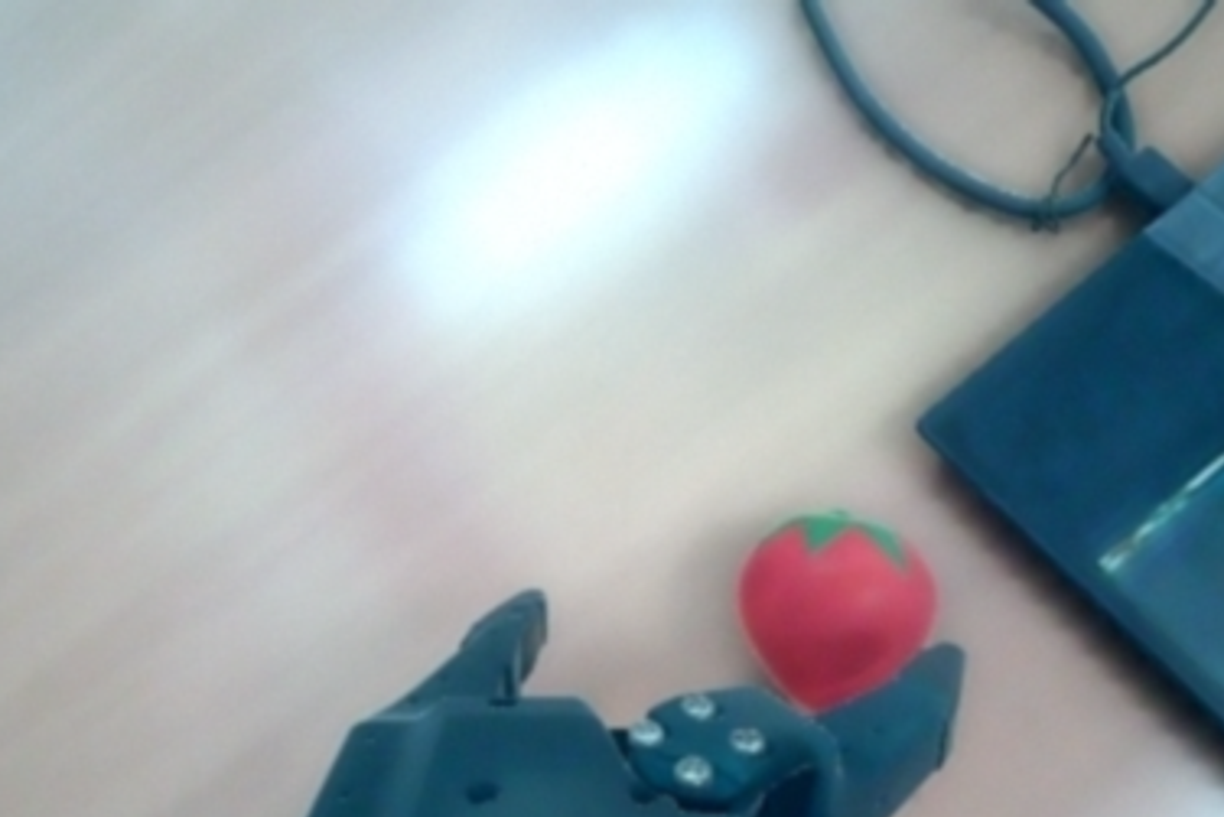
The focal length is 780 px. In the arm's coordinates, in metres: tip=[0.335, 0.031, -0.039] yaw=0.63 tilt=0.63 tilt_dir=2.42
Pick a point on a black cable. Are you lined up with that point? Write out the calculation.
Black cable: pixel (1001, 200)
Spot straight below the gripper: (633, 624)
Gap right in the image ~ 0.126 m
Gap up in the image ~ 0.137 m
Image right, in the arm's axes = (cos(yaw), sin(yaw)) = (cos(0.63), sin(0.63)) = (0.808, 0.589)
Image up, in the arm's axes = (-sin(yaw), cos(yaw)) = (-0.589, 0.808)
Move = gap right * image right + gap up * image up = 0.126 * (0.808, 0.589) + 0.137 * (-0.589, 0.808) = (0.021, 0.185) m
Goal = tip + move = (0.335, 0.031) + (0.021, 0.185) = (0.356, 0.216) m
Distance to move = sqrt(0.021**2 + 0.185**2) = 0.186 m
Lined up (within 0.02 m)? 0.186 >= 0.02, so no
